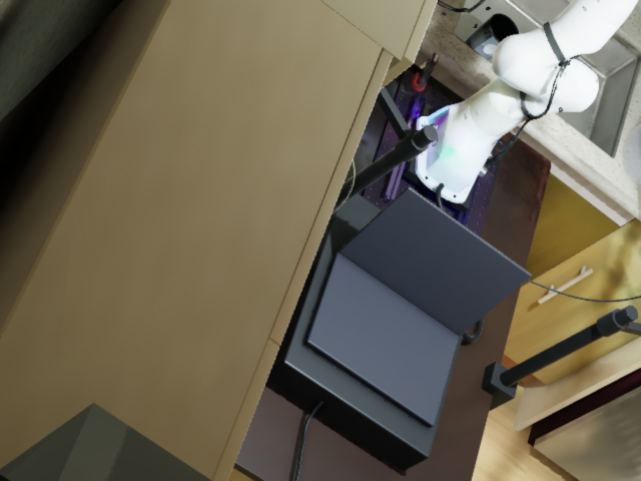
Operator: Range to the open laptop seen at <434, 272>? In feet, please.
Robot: 13.9 feet, roughly.
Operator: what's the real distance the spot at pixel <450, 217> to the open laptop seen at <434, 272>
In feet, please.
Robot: Just about 0.5 feet.
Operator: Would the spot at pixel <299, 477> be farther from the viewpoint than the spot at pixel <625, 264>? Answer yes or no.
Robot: no
